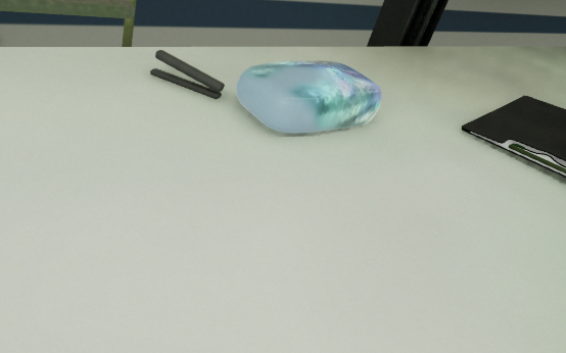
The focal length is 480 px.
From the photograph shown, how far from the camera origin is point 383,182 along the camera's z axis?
0.587 meters

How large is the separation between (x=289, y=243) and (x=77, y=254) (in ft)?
0.613

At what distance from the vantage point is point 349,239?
47.5 cm

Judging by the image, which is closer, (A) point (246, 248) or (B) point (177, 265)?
(B) point (177, 265)

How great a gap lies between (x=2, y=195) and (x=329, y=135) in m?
0.410

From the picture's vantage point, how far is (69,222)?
382 mm

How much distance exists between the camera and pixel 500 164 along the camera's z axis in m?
0.719

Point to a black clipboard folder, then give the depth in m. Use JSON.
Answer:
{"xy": [520, 131], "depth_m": 0.818}

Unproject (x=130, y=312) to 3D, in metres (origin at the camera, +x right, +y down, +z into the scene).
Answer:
(-0.109, 0.097, 0.330)

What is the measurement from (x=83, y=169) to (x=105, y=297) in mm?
159

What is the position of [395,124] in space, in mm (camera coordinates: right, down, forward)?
(165, -78, 741)

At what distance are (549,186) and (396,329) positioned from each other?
16.53 inches

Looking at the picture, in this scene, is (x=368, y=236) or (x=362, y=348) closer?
(x=362, y=348)

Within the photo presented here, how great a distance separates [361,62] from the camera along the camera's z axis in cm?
95.5

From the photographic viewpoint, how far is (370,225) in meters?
0.504

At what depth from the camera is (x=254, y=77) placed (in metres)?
0.616

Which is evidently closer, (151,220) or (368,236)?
(151,220)

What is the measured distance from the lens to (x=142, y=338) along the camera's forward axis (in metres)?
0.317
